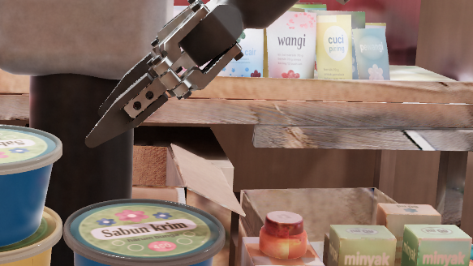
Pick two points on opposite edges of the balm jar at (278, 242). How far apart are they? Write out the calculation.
Real span ≈ 3.4 cm
Endpoints: (258, 240), (306, 245)
Span in the image = √((306 - 258)² + (245 - 240)²) = 48 px
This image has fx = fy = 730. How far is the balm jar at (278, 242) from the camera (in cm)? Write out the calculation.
Depth = focal length · real span / span in the image = 730 · 3.4 / 48 = 51.7 cm
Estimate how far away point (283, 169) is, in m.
2.387
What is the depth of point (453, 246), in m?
0.526
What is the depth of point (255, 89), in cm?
175.5
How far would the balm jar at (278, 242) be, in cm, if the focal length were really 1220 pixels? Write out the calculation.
Depth = focal length · real span / span in the image = 1220 · 3.4 / 48 = 86.4 cm
